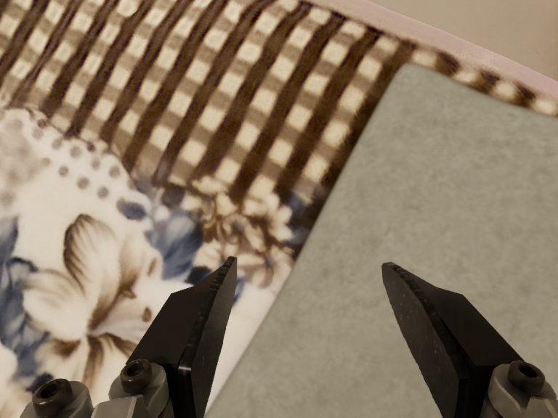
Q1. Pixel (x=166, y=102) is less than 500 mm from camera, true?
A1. yes

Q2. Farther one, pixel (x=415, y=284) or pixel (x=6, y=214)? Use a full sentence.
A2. Seen from the camera, of pixel (x=415, y=284) and pixel (x=6, y=214) the further one is pixel (x=6, y=214).

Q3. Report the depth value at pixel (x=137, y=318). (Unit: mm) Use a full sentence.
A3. The estimated depth of pixel (x=137, y=318) from the camera is 240 mm.

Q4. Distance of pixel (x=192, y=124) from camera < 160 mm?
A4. no

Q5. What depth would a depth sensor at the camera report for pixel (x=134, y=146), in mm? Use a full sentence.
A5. The estimated depth of pixel (x=134, y=146) from the camera is 253 mm.

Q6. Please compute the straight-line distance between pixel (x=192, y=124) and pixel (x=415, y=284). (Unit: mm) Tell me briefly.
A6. The Euclidean distance from pixel (x=192, y=124) to pixel (x=415, y=284) measures 207 mm.

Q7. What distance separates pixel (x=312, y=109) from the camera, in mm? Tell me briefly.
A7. The image puts pixel (x=312, y=109) at a depth of 233 mm.

